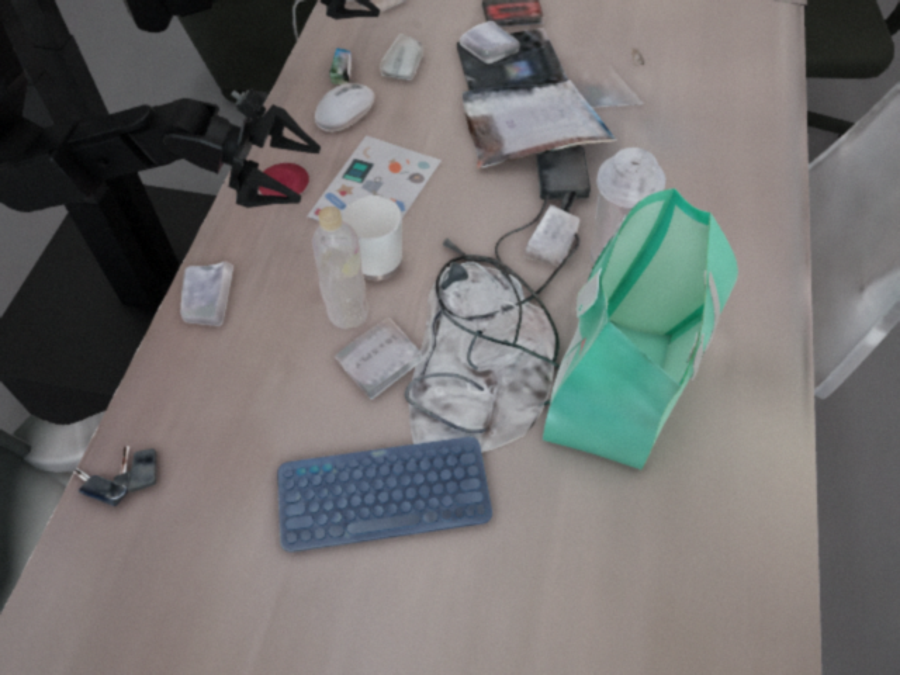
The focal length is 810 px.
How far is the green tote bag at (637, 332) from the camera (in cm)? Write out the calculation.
Physical size ≈ 34.7 cm
Endpoints: (583, 451), (694, 208)
Size in the image = √((694 − 583)² + (451 − 208)²) = 267 px
Distance from the camera = focal length × physical size ÷ size in the image = 810 × 34.7 ÷ 267 = 105.3 cm
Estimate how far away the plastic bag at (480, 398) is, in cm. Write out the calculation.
Physical size ≈ 17.0 cm
Endpoints: (426, 378), (537, 419)
Size in the image = √((537 − 426)² + (419 − 378)²) = 118 px
Distance from the camera = focal length × physical size ÷ size in the image = 810 × 17.0 ÷ 118 = 116.7 cm
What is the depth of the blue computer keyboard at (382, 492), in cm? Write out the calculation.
Physical size ≈ 27.3 cm
Endpoints: (278, 508), (486, 478)
Size in the image = √((486 − 278)² + (508 − 478)²) = 210 px
Distance from the camera = focal length × physical size ÷ size in the image = 810 × 27.3 ÷ 210 = 105.3 cm
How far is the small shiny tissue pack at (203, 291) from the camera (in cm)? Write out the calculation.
Physical size ≈ 6.7 cm
Endpoints: (183, 289), (227, 294)
Size in the image = √((227 − 183)² + (294 − 289)²) = 44 px
Distance from the camera = focal length × physical size ÷ size in the image = 810 × 6.7 ÷ 44 = 123.3 cm
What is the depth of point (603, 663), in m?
0.946
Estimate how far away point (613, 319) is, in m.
1.214
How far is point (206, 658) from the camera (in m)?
0.955
